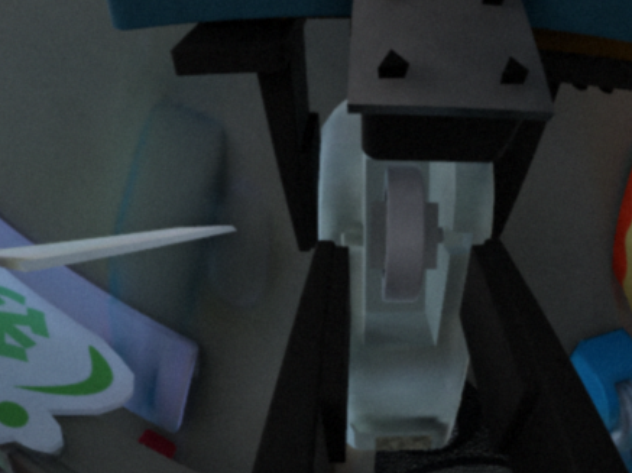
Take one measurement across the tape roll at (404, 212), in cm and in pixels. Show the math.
True span ≈ 3.7 cm
Edges: (403, 302), (405, 163)
Apparent span = √((405 - 403)² + (302 - 163)²) = 139 px
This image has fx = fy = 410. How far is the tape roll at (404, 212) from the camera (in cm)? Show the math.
Distance from the camera = focal length × true span / apparent span = 410 × 3.7 / 139 = 10.9 cm
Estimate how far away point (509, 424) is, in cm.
5.7
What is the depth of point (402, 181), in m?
0.104
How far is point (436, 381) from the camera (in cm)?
12.2
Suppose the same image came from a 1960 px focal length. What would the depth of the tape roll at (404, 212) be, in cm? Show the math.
Distance from the camera = focal length × true span / apparent span = 1960 × 3.7 / 139 = 52.2 cm
